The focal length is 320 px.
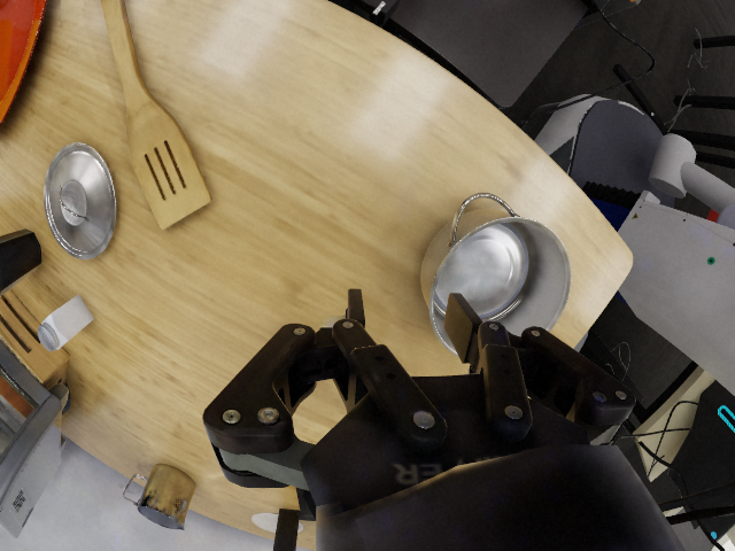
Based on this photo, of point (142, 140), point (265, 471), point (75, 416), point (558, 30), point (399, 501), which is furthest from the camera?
point (75, 416)

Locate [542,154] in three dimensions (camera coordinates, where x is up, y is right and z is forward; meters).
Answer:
(0.105, 0.152, 0.239)

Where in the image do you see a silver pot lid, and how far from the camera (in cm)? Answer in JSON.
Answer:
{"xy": [84, 235], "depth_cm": 23.8}

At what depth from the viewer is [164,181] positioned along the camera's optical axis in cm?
22.8

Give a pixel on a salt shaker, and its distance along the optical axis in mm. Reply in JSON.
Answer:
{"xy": [47, 333], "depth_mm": 209}

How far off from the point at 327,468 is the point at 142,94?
29.3cm

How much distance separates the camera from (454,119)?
0.750ft

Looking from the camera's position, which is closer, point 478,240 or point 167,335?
point 478,240

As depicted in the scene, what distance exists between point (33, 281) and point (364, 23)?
0.474 meters

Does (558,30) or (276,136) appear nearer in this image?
(276,136)

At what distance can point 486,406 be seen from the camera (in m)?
0.083

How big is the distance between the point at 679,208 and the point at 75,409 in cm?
229.3

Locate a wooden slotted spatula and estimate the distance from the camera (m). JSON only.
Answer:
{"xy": [151, 138], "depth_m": 0.211}

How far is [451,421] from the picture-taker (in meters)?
0.080

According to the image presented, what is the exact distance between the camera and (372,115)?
226mm

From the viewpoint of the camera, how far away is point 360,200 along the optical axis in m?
0.250

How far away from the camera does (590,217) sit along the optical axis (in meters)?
0.262

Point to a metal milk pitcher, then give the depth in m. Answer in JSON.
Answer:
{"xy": [170, 490], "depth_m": 0.336}

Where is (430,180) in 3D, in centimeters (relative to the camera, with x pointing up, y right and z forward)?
(7.5, 5.0, 24.6)

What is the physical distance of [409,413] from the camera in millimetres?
75

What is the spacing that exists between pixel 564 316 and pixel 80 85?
553 mm
